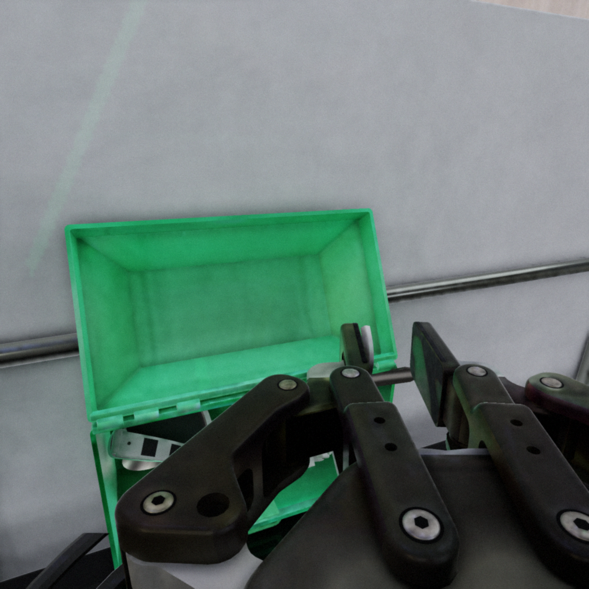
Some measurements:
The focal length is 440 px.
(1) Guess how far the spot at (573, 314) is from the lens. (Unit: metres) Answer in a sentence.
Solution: Along the camera's viewing axis, the spot at (573, 314) is 0.362 metres out.
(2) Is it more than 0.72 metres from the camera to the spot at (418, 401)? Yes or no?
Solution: no
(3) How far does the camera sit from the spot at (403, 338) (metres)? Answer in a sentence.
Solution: Looking through the camera, the spot at (403, 338) is about 0.296 metres away.
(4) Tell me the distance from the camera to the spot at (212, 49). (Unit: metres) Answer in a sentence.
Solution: The camera's distance to the spot at (212, 49) comes out to 0.190 metres.
